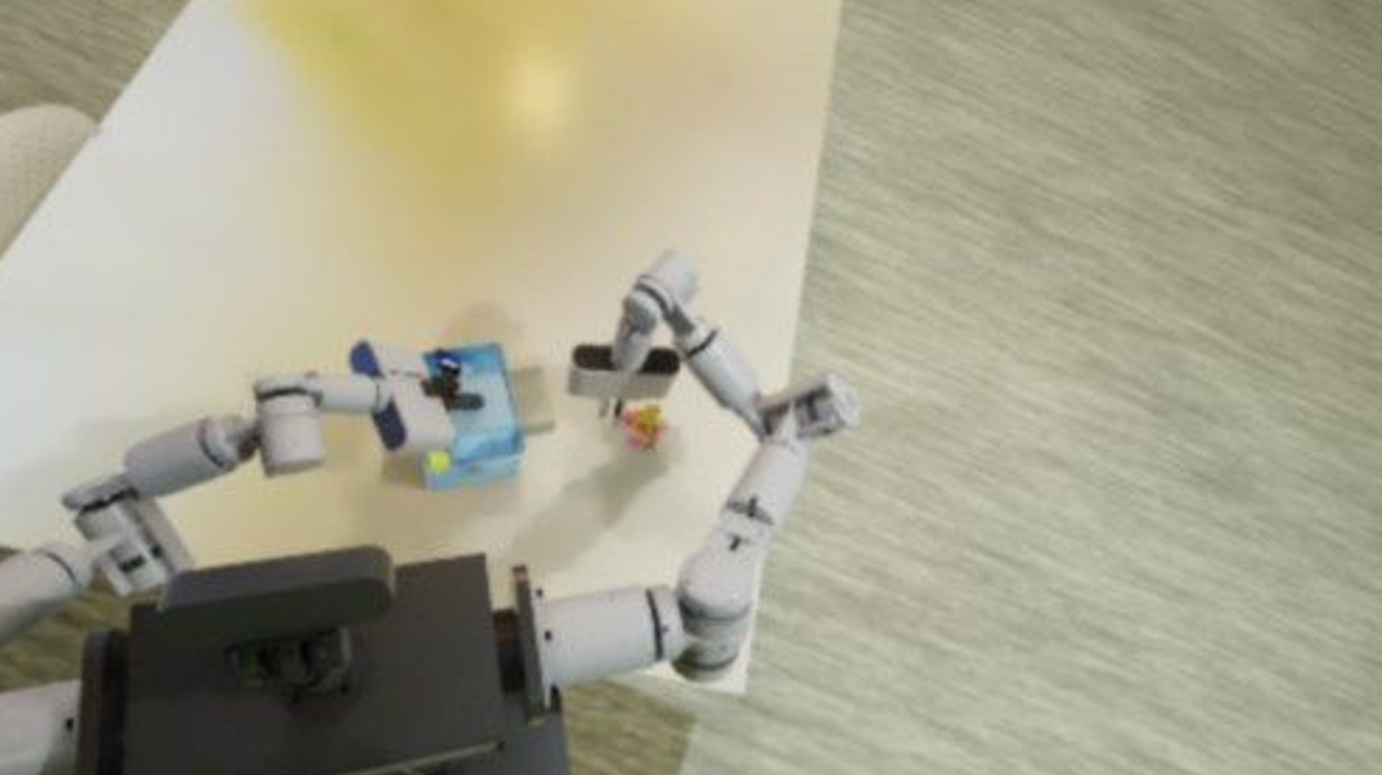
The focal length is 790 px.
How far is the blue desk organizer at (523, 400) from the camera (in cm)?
124.2
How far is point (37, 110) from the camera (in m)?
1.243
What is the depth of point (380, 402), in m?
1.012
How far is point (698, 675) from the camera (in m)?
0.919
